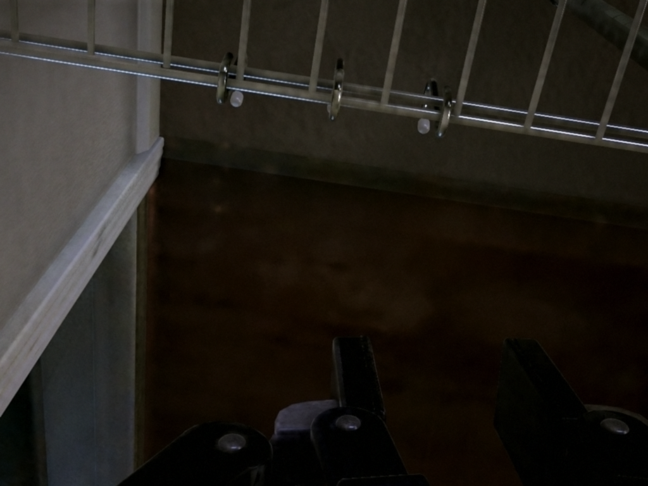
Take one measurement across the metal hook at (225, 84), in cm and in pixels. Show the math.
True size ~ 2.2 cm
Opposite edges: (223, 104), (230, 52)
Size in the image = sqrt((230 - 223)**2 + (104 - 52)**2) = 52 px
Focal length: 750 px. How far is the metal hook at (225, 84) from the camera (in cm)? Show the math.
Depth = focal length * true size / size in the image = 750 * 2.2 / 52 = 31.7 cm
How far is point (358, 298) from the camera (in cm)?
104.0
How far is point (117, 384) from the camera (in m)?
1.08
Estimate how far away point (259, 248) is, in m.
1.01
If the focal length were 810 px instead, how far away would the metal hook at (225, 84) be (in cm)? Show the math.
Depth = focal length * true size / size in the image = 810 * 2.2 / 52 = 34.3 cm
